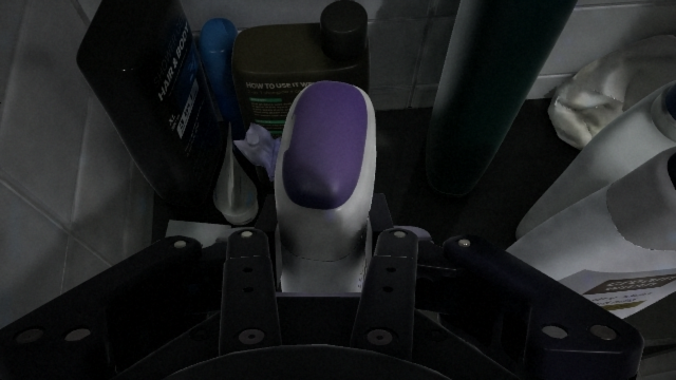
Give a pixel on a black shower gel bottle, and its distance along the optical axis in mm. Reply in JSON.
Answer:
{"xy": [179, 113], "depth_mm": 313}

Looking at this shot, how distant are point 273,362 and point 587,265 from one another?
17.5 centimetres

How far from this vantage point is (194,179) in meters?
0.369

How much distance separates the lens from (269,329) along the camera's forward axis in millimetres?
101

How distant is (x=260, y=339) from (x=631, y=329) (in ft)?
0.250

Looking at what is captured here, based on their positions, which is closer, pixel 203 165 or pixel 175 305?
pixel 175 305

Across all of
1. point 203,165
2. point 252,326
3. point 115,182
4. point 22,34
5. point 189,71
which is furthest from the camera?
point 203,165

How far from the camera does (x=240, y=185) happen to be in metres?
0.353

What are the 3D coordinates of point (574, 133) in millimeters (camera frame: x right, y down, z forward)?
(191, -46, 419)

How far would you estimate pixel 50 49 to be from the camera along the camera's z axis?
0.277m

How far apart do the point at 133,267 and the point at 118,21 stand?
7.22 inches

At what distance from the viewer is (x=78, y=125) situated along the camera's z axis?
30.3cm

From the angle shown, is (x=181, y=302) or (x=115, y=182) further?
(x=115, y=182)

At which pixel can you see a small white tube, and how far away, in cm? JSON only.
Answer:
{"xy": [236, 202], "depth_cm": 34.2}

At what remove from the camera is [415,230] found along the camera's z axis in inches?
6.63

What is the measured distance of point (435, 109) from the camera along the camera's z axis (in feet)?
1.215

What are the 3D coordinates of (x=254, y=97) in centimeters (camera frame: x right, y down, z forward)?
(-4.9, -5.4, 30.3)

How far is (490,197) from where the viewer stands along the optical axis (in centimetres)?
40.7

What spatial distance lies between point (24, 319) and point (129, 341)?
0.028 meters
